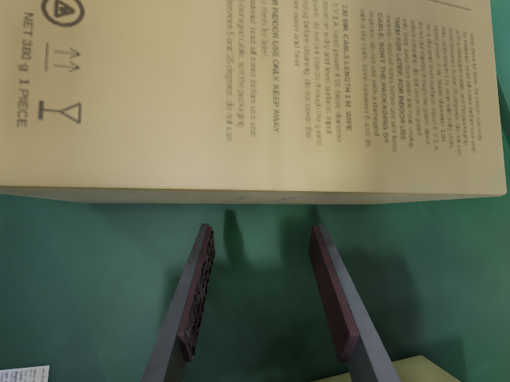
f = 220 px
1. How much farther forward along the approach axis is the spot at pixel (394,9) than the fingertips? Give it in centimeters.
3.2 cm
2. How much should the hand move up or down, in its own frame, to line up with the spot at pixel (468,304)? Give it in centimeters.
Down 10.7 cm
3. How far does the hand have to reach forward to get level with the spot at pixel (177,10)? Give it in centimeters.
0.6 cm
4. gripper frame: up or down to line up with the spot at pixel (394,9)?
Up
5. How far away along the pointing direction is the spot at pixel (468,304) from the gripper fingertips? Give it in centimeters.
2.9 cm
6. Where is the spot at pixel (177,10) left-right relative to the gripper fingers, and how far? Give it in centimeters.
Left 3.1 cm
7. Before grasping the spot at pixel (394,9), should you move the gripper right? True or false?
True
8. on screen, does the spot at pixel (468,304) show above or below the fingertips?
Below
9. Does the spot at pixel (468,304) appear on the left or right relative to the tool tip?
Right
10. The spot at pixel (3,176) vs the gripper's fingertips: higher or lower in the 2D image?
Higher
